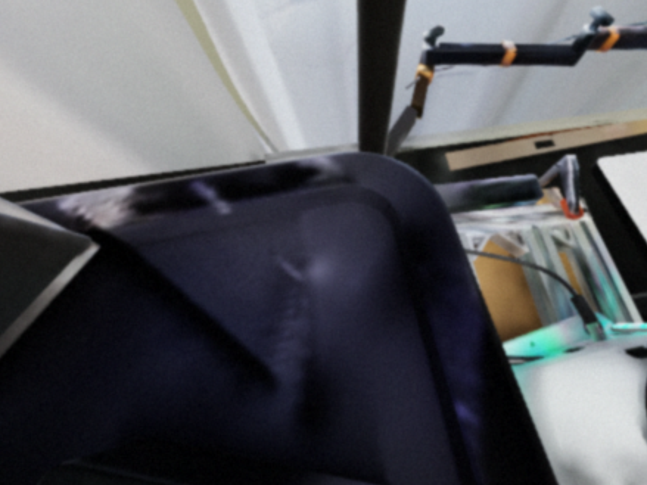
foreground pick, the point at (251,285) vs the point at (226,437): point at (226,437)
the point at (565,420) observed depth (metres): 0.215
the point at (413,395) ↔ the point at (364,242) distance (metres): 0.112
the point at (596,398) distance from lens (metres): 0.201
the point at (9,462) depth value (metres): 0.221
